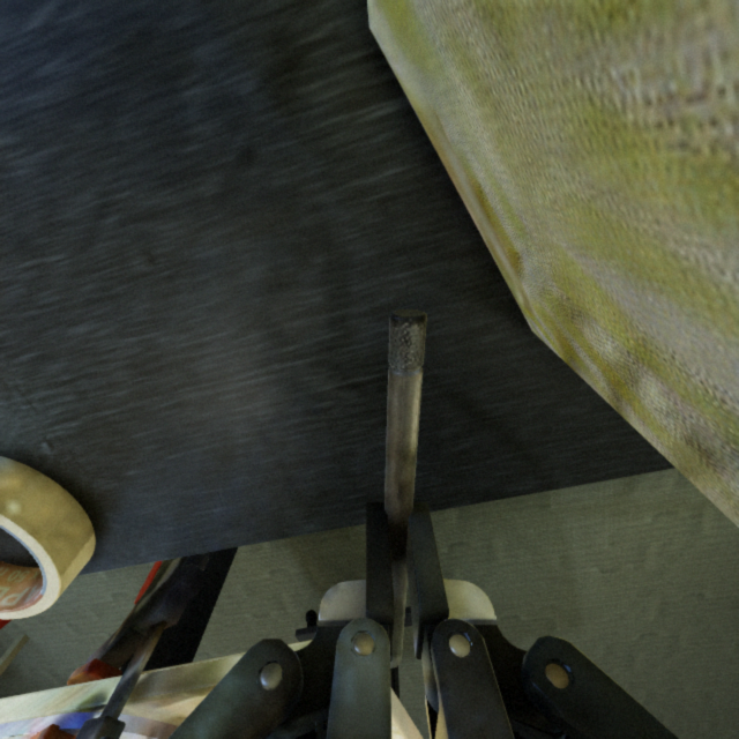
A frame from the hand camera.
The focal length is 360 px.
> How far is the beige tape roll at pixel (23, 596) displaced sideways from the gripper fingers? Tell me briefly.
That's 19.6 centimetres left.
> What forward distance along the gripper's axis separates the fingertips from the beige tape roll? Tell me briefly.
Roughly 3.4 centimetres ahead of the tips.
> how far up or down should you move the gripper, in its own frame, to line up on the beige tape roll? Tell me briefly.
Target offset 9.1 centimetres down.
